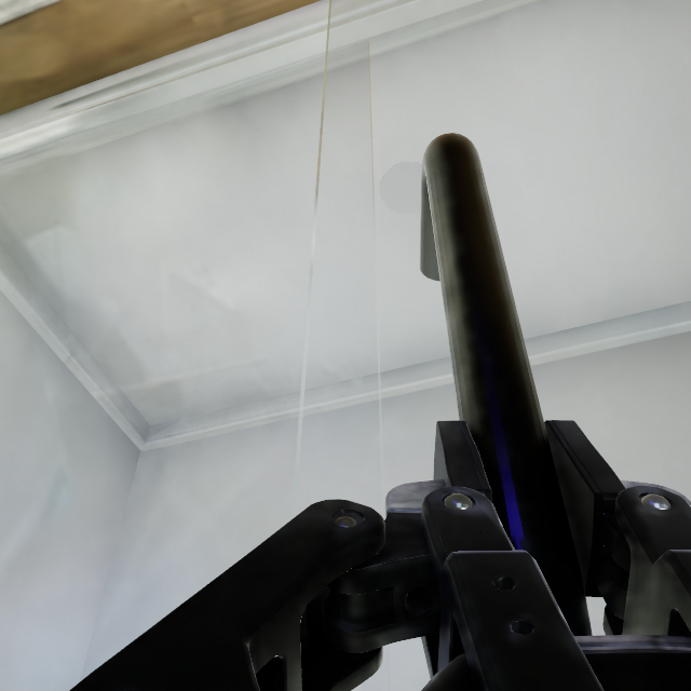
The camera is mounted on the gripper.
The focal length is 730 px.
Taking depth into account, point (265, 649) and point (202, 638) are 0.9 cm apart.
A string stretched from point (228, 2) to point (125, 650) would measure 115.7 cm.
Point (125, 650) has a depth from the camera of 8.7 cm.
In this photo, of point (228, 2) and point (687, 629), the more distant one is point (228, 2).
The z-distance from the camera to point (265, 649) is 9.4 cm.
Comparing point (537, 531) with point (202, 638), the nearer to the camera is point (202, 638).
